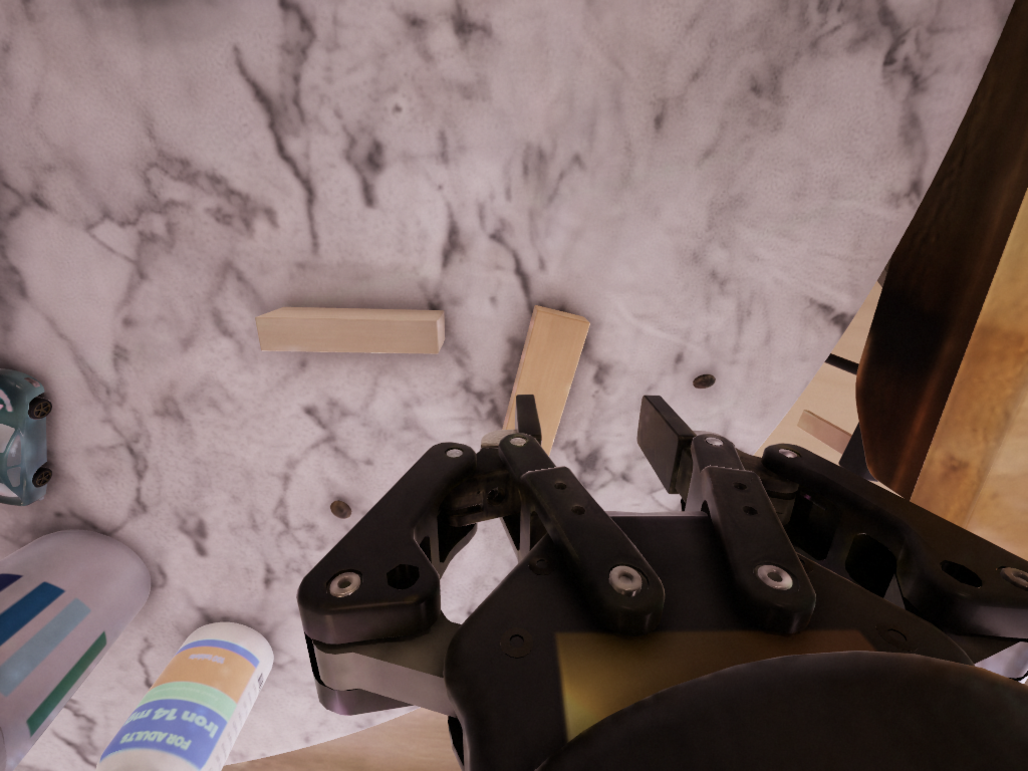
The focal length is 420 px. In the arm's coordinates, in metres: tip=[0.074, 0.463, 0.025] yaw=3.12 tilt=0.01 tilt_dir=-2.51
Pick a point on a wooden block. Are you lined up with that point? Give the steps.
Wooden block: pixel (382, 326)
Where the gripper would land: (570, 386)
Error right in the picture ≈ -0.084 m
Error up in the picture ≈ 0.030 m
Picture right, in the arm's axes = (cos(yaw), sin(yaw)) = (cos(3.12), sin(3.12)) = (-1.000, 0.022)
Picture up, in the arm's axes = (-sin(yaw), cos(yaw)) = (-0.022, -1.000)
Move = error right × picture right + error up × picture up = -0.084 × (-1.000, 0.022) + 0.030 × (-0.022, -1.000) = (0.083, -0.032) m
New position = tip + move = (0.074, 0.463) + (0.083, -0.032) = (0.157, 0.431) m
Distance to move = √(0.083² + (-0.032)²) = 0.089 m
Lined up (within 0.02 m)? 0.089 ≥ 0.02, so no
